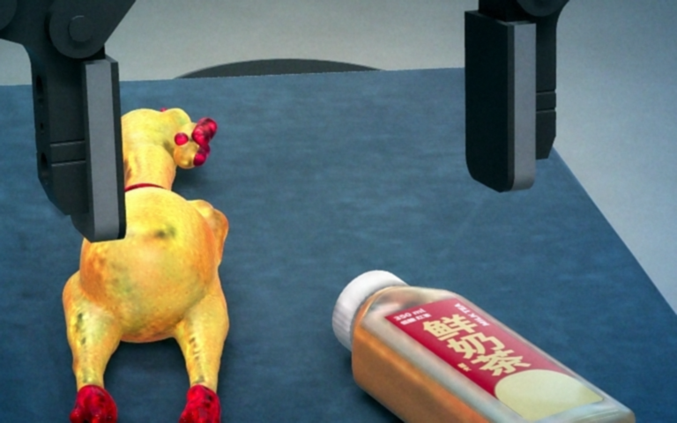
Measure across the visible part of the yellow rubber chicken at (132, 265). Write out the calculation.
Real size ≈ 6.7 cm
Opposite edges: (79, 265), (218, 265)
Size in pixels = 218 - 79 = 139 px
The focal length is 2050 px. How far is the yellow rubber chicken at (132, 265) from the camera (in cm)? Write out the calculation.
Depth = focal length × real size / size in pixels = 2050 × 6.7 / 139 = 98.8 cm
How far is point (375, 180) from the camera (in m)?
1.165
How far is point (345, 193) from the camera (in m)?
1.146
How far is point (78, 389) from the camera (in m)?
0.917
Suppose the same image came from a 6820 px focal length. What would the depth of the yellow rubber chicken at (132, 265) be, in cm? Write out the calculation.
Depth = focal length × real size / size in pixels = 6820 × 6.7 / 139 = 328.7 cm
